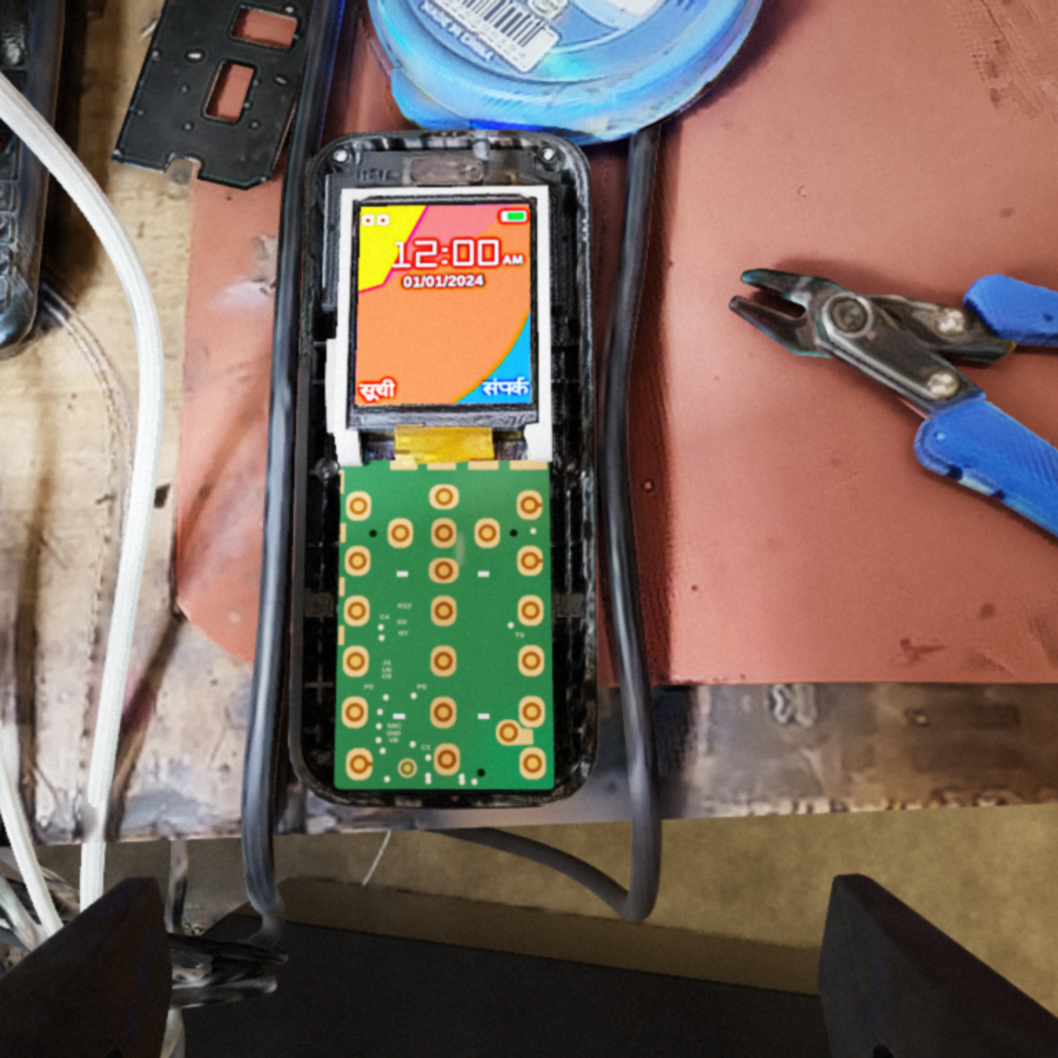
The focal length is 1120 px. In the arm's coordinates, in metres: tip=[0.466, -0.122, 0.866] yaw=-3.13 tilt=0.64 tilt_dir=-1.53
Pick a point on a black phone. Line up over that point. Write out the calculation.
Black phone: at (502, 601)
Spot straight below the gripper: (501, 767)
Offset right in the image ≈ 0.000 m
Offset up in the image ≈ 0.039 m
Image right, in the arm's axes = (cos(yaw), sin(yaw)) = (cos(-3.13), sin(-3.13)) = (-1.000, -0.012)
Image up, in the arm's axes = (-sin(yaw), cos(yaw)) = (0.012, -1.000)
Move = offset right × image right + offset up × image up = 0.000 × (-1.000, -0.012) + 0.039 × (0.012, -1.000) = (0.000, -0.039) m
Target = tip + move = (0.466, -0.122) + (0.000, -0.039) = (0.466, -0.161) m
Length of the move = √(0.000² + (-0.039)²) = 0.039 m
Already lined up (within 0.02 m)? 0.039 ≥ 0.02, so no
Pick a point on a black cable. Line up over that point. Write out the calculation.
Black cable: at (635, 642)
Spot straight below the gripper: (501, 767)
Offset right in the image ≈ 0.022 m
Offset up in the image ≈ 0.034 m
Image right, in the arm's axes = (cos(yaw), sin(yaw)) = (cos(-3.13), sin(-3.13)) = (-1.000, -0.012)
Image up, in the arm's axes = (-sin(yaw), cos(yaw)) = (0.012, -1.000)
Move = offset right × image right + offset up × image up = 0.022 × (-1.000, -0.012) + 0.034 × (0.012, -1.000) = (-0.022, -0.034) m
Target = tip + move = (0.466, -0.122) + (-0.022, -0.034) = (0.444, -0.156) m
Length of the move = √((-0.022)² + (-0.034)²) = 0.040 m
Already lined up (within 0.02 m)? 0.040 ≥ 0.02, so no
